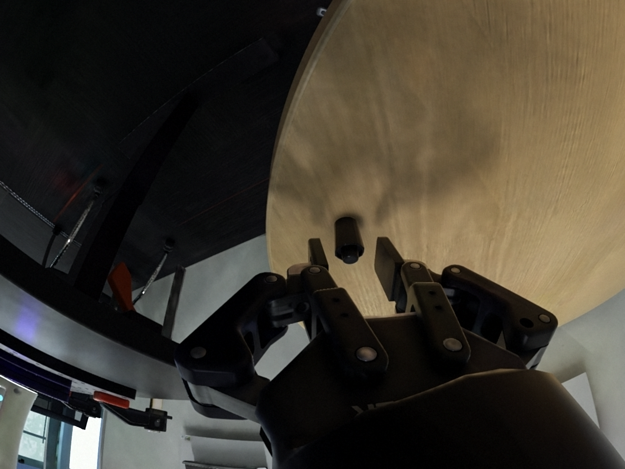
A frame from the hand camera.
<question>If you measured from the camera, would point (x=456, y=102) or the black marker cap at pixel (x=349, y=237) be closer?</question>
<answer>point (x=456, y=102)</answer>
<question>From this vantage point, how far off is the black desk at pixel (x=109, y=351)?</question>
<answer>Roughly 13.9 cm.</answer>
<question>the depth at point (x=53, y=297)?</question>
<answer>10.0 cm, roughly.</answer>
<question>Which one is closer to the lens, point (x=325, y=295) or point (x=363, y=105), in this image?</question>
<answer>Point (x=325, y=295) is the nearer one.</answer>
